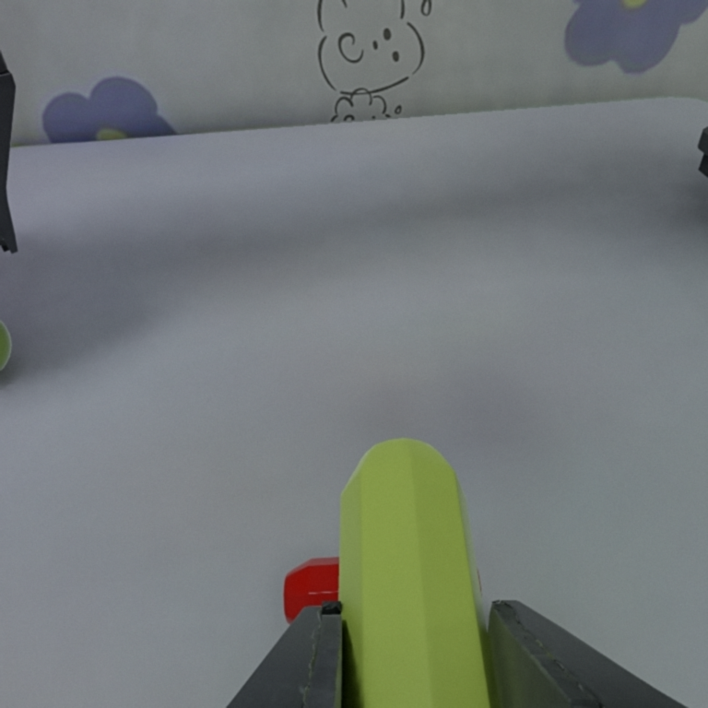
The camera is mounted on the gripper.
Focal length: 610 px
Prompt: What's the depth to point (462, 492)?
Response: about 0.094 m

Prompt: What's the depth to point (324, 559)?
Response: about 0.168 m

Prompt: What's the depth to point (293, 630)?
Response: about 0.072 m

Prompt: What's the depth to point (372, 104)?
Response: about 0.520 m

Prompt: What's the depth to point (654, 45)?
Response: about 0.511 m

